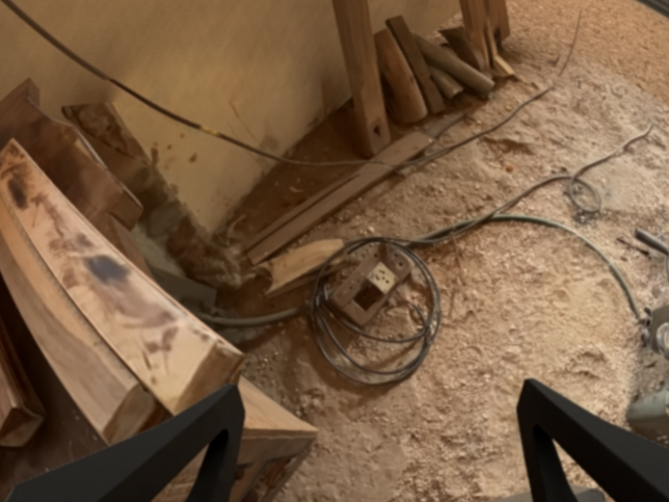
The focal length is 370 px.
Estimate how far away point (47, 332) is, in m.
0.185
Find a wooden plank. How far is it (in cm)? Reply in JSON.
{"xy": [283, 235], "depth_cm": 126.9}
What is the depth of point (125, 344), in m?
0.182
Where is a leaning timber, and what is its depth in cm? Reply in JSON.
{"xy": [483, 2], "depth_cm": 149.6}
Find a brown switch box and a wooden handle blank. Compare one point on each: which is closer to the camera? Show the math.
Brown switch box: pixel (359, 296), depth ~ 119.8 cm
Wooden handle blank: pixel (19, 431), depth ~ 17.3 cm
Compare the depths: 17.3 < 119.8
Closer to the camera: wooden handle blank
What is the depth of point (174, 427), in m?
0.072
